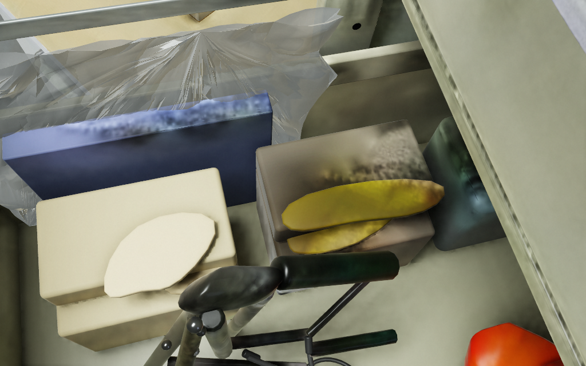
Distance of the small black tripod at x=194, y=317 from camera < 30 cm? Yes
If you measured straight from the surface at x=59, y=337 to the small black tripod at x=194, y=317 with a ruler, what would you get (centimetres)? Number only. 27.6
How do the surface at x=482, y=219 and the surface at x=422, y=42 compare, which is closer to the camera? surface at x=422, y=42
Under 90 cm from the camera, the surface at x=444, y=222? Yes
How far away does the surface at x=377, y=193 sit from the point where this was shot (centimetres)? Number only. 35.7
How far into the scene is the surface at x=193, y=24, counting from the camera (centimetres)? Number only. 76.2
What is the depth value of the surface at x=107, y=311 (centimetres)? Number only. 35.1
